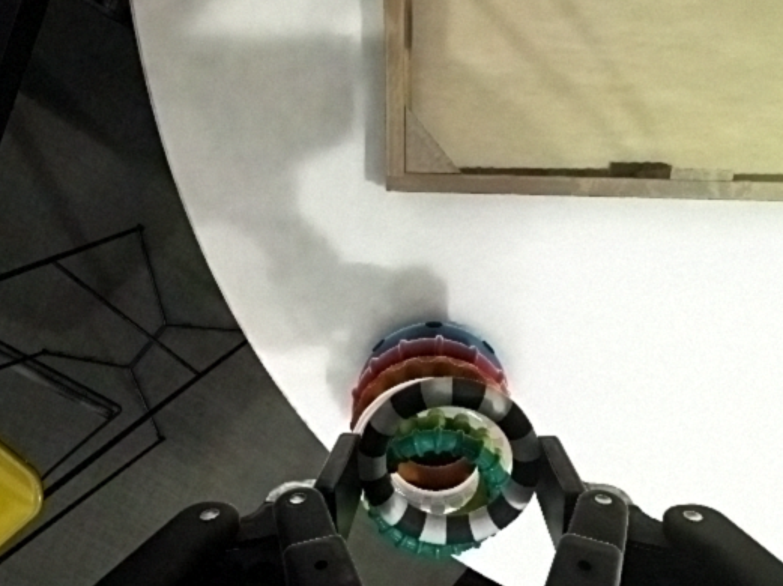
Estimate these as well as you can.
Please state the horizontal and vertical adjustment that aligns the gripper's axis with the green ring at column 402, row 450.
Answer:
19mm left, 15mm down
